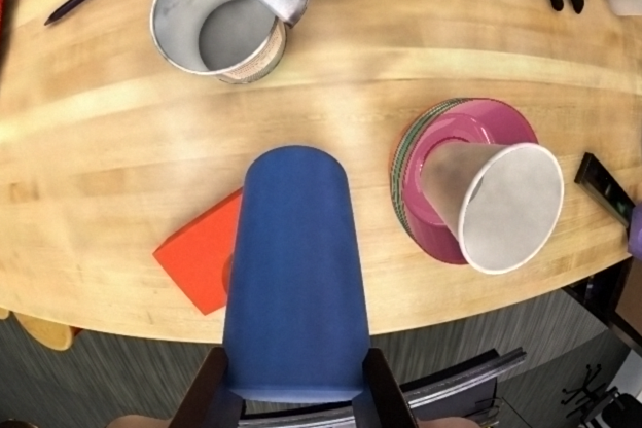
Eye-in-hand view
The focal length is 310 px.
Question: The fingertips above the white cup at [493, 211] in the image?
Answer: No.

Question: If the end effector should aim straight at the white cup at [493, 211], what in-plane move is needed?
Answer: Roughly 146 millimeters to the right and 25 millimeters up.

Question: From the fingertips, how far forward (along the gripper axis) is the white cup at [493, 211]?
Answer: Still 133 millimeters.

